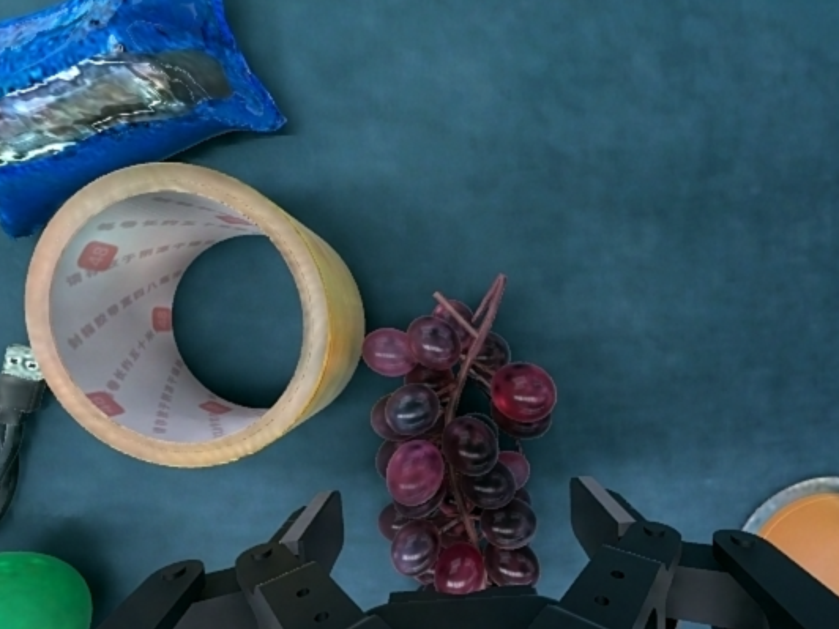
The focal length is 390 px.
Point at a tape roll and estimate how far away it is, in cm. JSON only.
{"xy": [85, 297], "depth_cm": 12.5}
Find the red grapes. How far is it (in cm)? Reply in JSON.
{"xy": [516, 399], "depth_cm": 12.0}
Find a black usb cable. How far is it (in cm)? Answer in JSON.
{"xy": [11, 380], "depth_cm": 15.9}
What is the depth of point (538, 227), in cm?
16.5
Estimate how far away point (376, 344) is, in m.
0.14
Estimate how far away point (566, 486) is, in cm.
17.8
